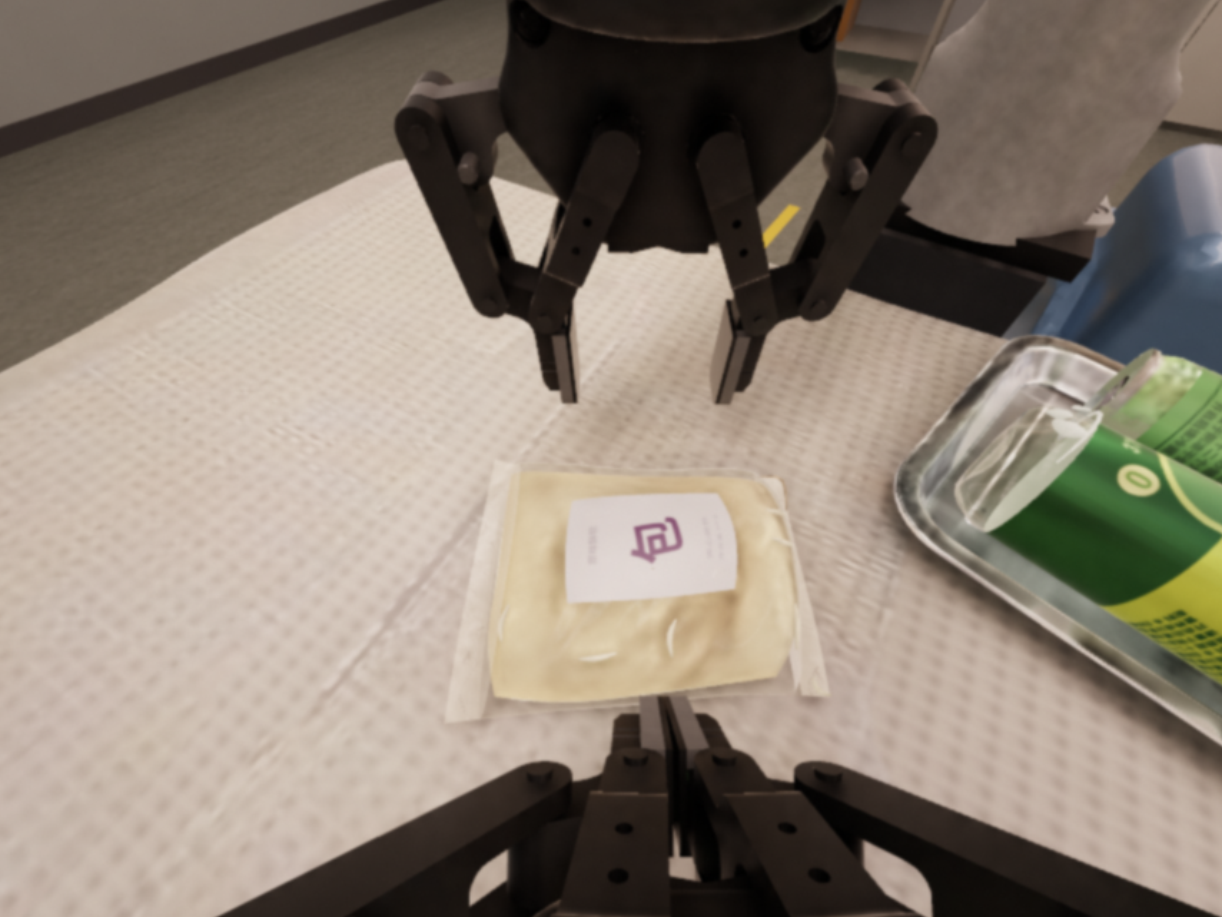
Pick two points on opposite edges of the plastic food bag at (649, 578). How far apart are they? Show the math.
True size: about 13.1 cm
Opposite edges: (468, 591), (801, 568)
Size in the image = sqrt((801 - 468)^2 + (591 - 568)^2) = 334 px
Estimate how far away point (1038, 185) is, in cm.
31.9
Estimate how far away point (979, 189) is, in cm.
33.0
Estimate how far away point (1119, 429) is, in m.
0.215
